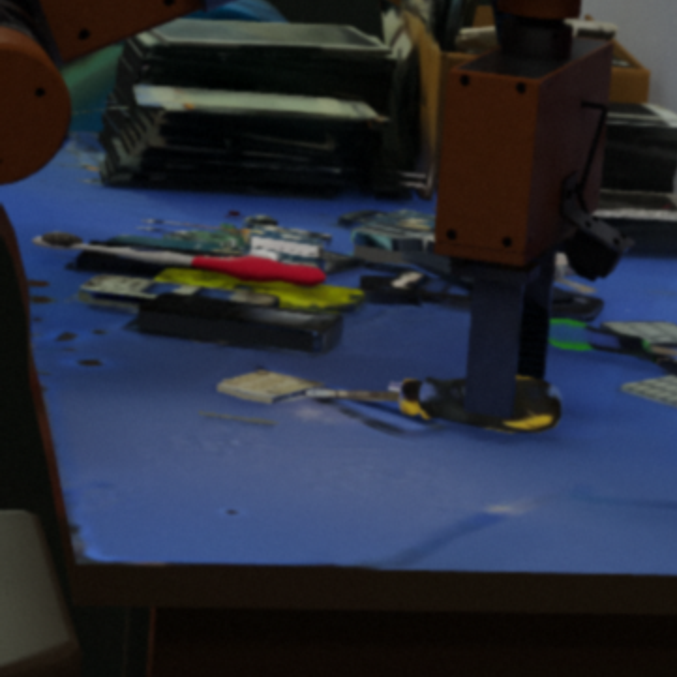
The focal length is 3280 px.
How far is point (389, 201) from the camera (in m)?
2.167
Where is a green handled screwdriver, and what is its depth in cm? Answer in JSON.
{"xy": [638, 346], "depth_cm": 178.3}
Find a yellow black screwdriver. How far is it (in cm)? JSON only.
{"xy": [441, 394], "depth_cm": 161.3}
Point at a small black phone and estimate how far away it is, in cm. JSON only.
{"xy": [255, 327], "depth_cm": 173.7}
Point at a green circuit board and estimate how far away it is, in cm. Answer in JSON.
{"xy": [227, 239], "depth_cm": 198.0}
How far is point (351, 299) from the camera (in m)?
1.844
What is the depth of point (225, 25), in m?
2.278
